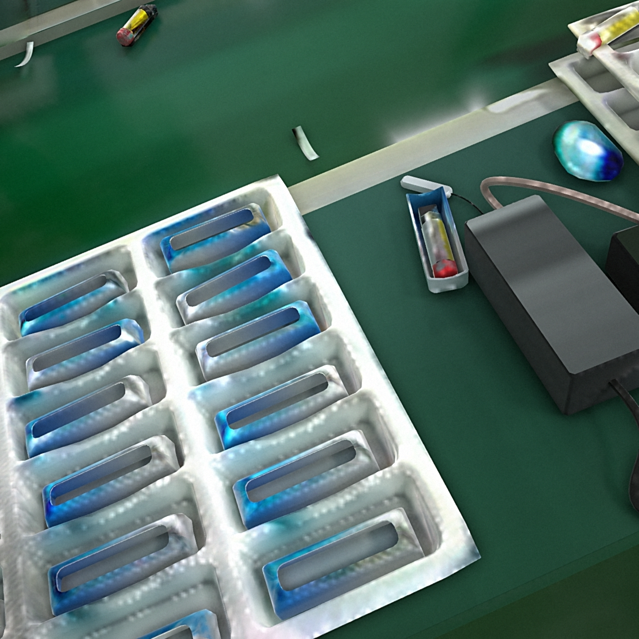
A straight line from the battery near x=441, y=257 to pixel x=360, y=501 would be 0.17 m long.
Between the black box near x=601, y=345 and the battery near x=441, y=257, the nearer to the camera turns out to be the black box.
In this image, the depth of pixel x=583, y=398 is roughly 0.36 m.
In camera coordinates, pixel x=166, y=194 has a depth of 0.57 m.
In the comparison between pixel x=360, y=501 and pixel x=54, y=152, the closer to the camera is pixel x=360, y=501.
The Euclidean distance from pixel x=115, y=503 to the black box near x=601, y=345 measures 0.28 m.
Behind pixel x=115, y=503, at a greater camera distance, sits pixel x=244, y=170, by 0.19 m.
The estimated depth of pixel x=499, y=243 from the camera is 0.40 m.
